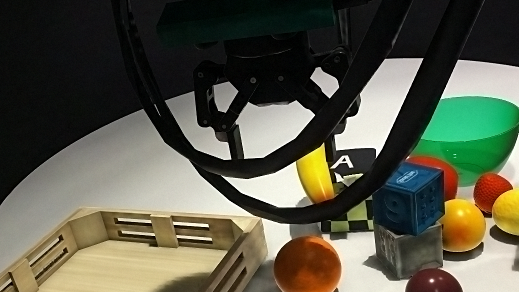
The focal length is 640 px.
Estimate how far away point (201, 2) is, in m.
0.493
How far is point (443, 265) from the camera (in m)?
0.707
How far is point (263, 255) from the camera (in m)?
0.788
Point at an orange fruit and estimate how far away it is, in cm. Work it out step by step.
Pixel: (297, 270)
Edge pixels: (273, 269), (341, 269)
Span in pixels = 341 - 273 = 68 px
Physical span ≈ 7.1 cm
Depth = focal length × physical span / span in pixels = 640 × 7.1 / 68 = 66.8 cm
